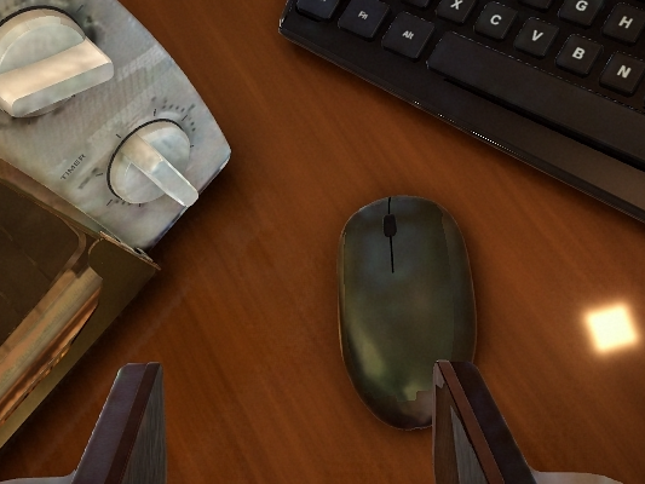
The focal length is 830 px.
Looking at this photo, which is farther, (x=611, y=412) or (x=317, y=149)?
(x=317, y=149)

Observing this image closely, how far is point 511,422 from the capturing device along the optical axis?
0.315 meters

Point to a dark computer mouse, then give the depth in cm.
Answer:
(409, 281), 31.6 cm

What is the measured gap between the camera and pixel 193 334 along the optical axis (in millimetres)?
367

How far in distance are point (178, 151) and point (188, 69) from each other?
0.103 metres

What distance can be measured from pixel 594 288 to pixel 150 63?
18.7cm

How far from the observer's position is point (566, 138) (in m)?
0.330

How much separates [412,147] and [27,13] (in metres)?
0.176

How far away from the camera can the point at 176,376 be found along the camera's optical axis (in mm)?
363

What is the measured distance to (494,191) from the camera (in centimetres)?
34.6

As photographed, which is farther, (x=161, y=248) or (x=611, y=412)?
(x=161, y=248)

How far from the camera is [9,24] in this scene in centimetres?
24.2

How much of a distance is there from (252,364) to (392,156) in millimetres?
109

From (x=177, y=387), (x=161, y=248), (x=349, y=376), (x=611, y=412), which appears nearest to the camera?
(x=611, y=412)

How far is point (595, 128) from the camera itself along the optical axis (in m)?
0.324

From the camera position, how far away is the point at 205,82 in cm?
40.8

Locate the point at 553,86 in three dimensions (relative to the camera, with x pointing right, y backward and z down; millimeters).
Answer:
(92, -334, -62)

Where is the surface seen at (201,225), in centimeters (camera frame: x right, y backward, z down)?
(-5.6, -38.3, -0.8)
